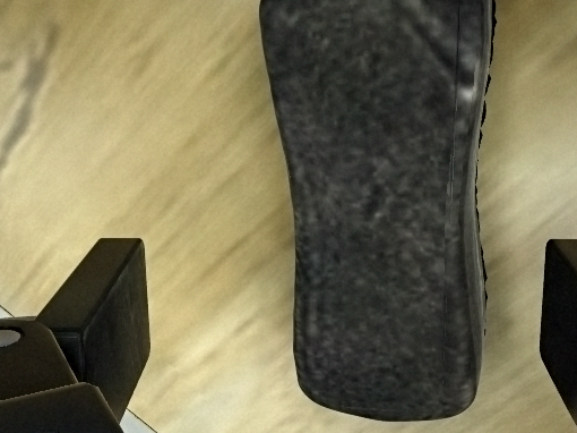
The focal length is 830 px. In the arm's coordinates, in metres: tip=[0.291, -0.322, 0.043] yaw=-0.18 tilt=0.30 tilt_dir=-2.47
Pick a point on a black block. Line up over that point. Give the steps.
Black block: at (390, 236)
Going straight down, the gripper lands at: (385, 153)
Offset right in the image ≈ 0.002 m
Offset up in the image ≈ -0.023 m
Image right, in the arm's axes = (cos(yaw), sin(yaw)) = (cos(-0.18), sin(-0.18)) = (0.984, -0.179)
Image up, in the arm's axes = (-sin(yaw), cos(yaw)) = (0.179, 0.984)
Move = offset right × image right + offset up × image up = 0.002 × (0.984, -0.179) + (-0.023) × (0.179, 0.984) = (-0.002, -0.023) m
Goal = tip + move = (0.291, -0.322) + (-0.002, -0.023) = (0.289, -0.345) m
Length of the move = √((-0.002)² + (-0.023)²) = 0.023 m
Already lined up (within 0.02 m)? 0.023 ≥ 0.02, so no
